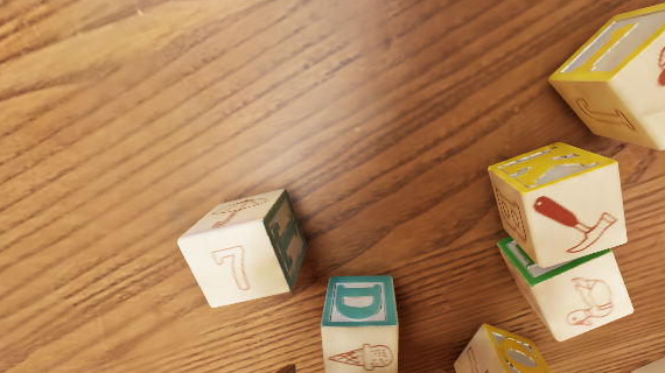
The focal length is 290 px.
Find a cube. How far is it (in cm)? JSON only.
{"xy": [356, 304], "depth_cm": 11.8}
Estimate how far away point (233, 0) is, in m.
0.100
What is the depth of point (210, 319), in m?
0.144
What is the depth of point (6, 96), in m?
0.110
